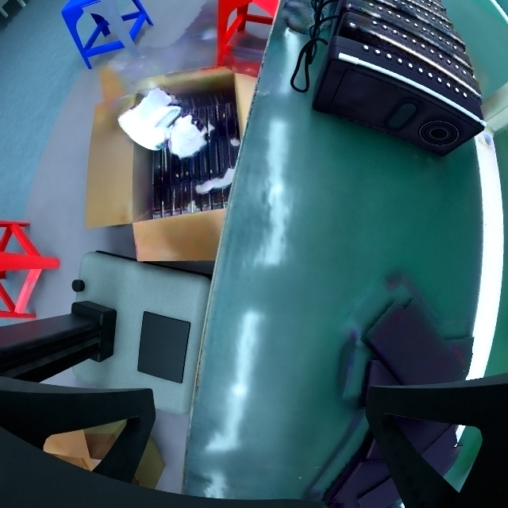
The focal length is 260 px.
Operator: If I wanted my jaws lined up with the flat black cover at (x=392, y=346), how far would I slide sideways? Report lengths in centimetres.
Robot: right 11.9 cm
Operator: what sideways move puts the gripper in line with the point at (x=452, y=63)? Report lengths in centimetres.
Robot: right 19.1 cm
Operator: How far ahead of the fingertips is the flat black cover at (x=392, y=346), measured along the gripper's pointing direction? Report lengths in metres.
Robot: 0.108 m
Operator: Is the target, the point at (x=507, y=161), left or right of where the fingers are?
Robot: right
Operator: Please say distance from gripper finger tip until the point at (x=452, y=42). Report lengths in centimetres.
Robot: 38.1 cm
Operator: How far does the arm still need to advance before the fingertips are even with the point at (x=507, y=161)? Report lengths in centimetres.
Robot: 12.6 cm
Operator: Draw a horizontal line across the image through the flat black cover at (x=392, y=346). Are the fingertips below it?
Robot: yes
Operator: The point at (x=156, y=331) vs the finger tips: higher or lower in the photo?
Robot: higher
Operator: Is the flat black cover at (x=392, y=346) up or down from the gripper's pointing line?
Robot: down
